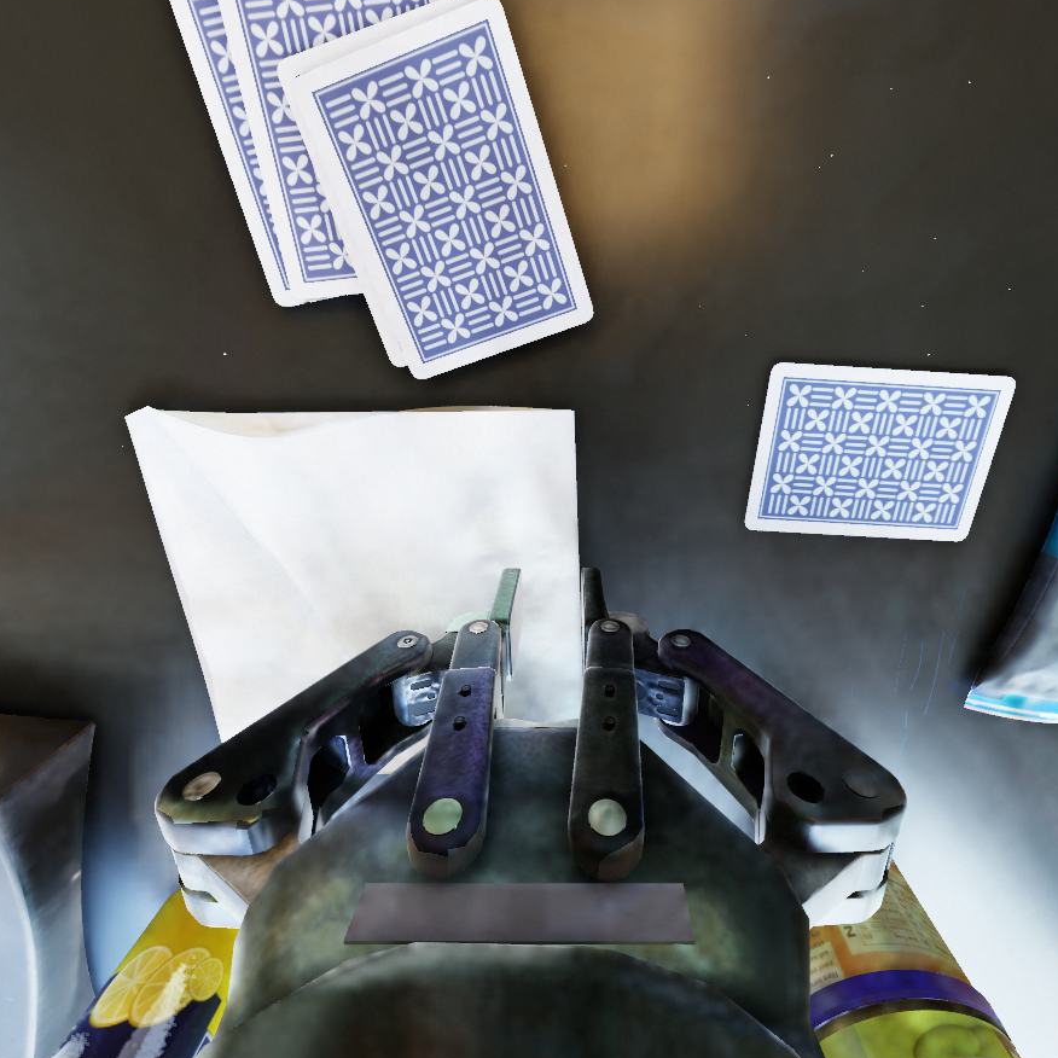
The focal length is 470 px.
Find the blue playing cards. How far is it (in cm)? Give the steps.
Pixel: (469, 243)
Endpoints: (354, 235), (546, 154)
Size in the image = √((546 − 354)² + (235 − 154)²) = 208 px
True size ≈ 6.3 cm
Distance from the camera = focal length × true size / size in the image = 470 × 6.3 / 208 = 14.2 cm
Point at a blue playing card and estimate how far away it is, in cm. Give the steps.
Pixel: (925, 483)
Endpoints: (758, 445), (991, 460)
Size in the image = √((991 − 758)² + (460 − 445)²) = 233 px
True size ≈ 8.8 cm
Distance from the camera = focal length × true size / size in the image = 470 × 8.8 / 233 = 17.8 cm
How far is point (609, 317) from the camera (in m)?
0.161
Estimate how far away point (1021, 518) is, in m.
0.183
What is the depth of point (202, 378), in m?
0.166
